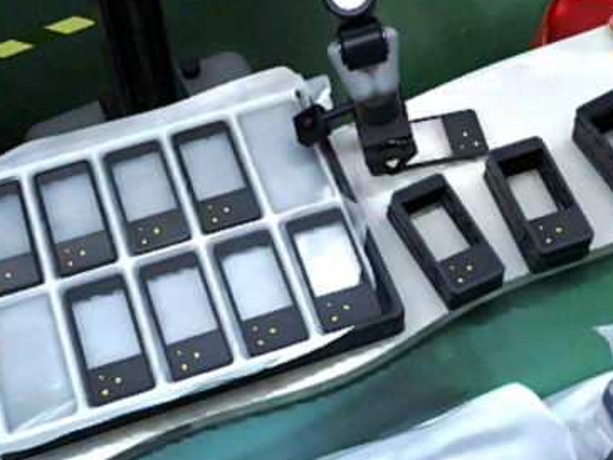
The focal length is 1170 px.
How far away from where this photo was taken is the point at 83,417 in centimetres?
134.6

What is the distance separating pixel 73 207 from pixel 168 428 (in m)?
0.322

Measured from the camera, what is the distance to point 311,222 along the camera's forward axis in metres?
1.479

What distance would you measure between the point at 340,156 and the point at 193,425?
16.37 inches

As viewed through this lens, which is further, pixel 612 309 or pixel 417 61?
pixel 417 61

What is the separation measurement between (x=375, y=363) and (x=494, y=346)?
0.499 ft

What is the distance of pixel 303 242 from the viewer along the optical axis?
147.3cm

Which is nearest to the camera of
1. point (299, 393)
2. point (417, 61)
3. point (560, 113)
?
point (299, 393)

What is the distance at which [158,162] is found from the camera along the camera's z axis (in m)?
1.540

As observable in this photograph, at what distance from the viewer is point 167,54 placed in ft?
6.554

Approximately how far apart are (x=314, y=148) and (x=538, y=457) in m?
0.489

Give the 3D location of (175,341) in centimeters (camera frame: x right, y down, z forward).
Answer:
(-15.7, 13.4, 140.6)

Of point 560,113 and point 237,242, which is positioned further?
point 560,113

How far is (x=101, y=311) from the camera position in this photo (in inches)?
56.26

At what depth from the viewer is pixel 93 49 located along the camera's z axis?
102.61 inches

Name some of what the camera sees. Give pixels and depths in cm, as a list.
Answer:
- white compartment tray (49, 287): 143.2 cm

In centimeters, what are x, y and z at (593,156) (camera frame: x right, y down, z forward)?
(37.7, -9.6, 154.4)

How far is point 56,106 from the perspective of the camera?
8.291 ft
